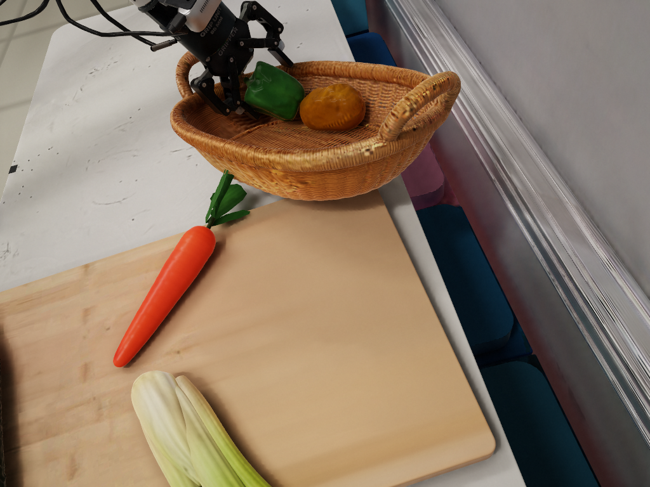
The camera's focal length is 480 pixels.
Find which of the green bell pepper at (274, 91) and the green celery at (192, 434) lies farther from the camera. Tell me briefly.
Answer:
I think the green bell pepper.
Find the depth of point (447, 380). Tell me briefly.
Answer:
Roughly 44.3cm.
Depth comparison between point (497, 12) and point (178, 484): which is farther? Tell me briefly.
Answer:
Point (497, 12).
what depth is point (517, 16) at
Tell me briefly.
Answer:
Depth: 63.6cm.
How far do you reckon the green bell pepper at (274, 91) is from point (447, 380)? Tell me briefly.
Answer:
Roughly 43.5cm.
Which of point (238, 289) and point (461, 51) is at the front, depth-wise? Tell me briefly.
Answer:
Should be point (238, 289).
